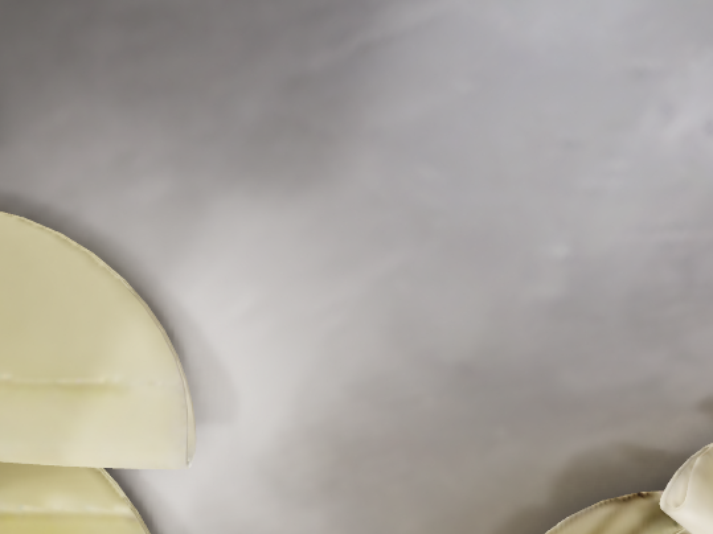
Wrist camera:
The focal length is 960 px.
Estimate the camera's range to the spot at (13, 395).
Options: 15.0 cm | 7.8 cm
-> 15.0 cm
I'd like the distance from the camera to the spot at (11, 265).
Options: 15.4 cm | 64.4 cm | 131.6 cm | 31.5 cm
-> 15.4 cm
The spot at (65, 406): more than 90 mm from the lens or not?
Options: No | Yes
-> Yes
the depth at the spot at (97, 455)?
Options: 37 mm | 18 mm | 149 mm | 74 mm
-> 149 mm
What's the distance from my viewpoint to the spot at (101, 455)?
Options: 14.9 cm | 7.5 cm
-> 14.9 cm
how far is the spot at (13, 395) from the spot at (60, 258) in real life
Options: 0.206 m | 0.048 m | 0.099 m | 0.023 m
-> 0.023 m
